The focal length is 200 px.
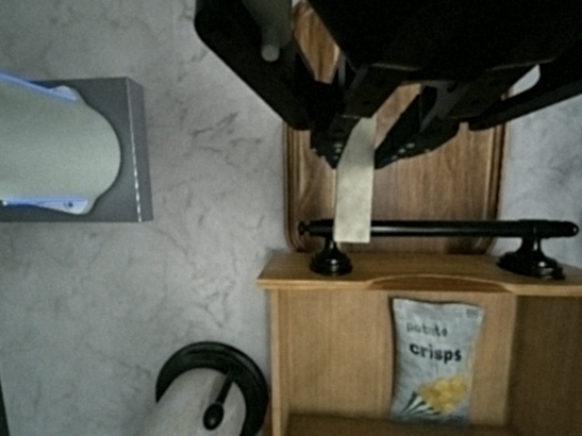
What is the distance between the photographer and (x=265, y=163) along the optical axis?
0.33 m

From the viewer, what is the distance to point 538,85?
64 millimetres

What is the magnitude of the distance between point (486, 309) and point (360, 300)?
179 millimetres

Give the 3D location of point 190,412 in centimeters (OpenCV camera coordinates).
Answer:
(-14.1, 27.6, 31.0)

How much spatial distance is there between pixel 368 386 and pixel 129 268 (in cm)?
44.7

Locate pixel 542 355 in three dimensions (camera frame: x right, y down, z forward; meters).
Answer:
(0.326, 0.176, 0.250)

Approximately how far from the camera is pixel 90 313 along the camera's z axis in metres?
0.40

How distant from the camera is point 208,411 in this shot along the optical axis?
0.29 m

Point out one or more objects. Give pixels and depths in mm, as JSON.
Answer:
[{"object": "black roll holder", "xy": [234, 358], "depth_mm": 367}, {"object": "chips bag", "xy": [442, 362], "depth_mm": 265}]

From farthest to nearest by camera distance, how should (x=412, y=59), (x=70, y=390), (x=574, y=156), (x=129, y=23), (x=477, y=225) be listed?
(x=70, y=390), (x=129, y=23), (x=574, y=156), (x=477, y=225), (x=412, y=59)

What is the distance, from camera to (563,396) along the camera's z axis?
0.23 metres

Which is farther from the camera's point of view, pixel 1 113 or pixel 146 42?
pixel 146 42

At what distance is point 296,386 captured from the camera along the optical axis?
330 millimetres

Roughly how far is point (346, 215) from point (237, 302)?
11.20 inches

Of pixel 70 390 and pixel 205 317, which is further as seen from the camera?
pixel 70 390

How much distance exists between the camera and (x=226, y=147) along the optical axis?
1.083 feet

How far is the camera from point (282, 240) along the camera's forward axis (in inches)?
13.44

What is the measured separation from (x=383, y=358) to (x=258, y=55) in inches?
15.37
